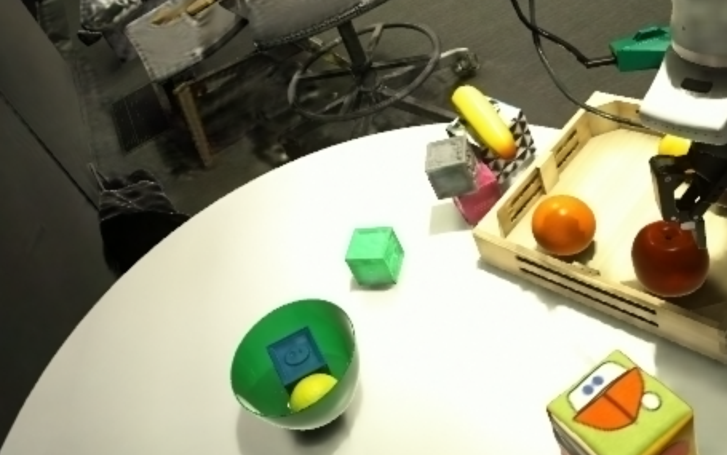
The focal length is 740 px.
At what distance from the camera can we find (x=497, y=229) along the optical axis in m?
0.89

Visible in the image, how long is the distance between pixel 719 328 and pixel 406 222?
17.19 inches

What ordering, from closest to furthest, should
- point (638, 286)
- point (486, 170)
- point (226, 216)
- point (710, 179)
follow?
point (710, 179) < point (638, 286) < point (486, 170) < point (226, 216)

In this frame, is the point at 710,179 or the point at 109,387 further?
the point at 109,387

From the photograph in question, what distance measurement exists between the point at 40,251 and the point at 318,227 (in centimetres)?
104.5

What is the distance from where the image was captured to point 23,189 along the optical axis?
196.7cm

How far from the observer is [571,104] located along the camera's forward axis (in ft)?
7.35

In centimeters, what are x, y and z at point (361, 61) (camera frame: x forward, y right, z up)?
(227.9, -0.6, 52.0)

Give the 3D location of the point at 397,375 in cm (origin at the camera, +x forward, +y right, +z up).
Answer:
(85.9, 3.8, -17.0)

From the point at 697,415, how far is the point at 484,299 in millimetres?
262

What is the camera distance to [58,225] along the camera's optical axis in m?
2.09

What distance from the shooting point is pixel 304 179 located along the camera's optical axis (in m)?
1.18

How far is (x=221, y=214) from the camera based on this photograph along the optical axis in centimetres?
119.8

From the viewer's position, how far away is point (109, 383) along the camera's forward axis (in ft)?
3.34

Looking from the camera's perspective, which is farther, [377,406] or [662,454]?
[377,406]

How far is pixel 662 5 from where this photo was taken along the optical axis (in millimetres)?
2424

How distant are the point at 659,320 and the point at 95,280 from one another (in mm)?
1752
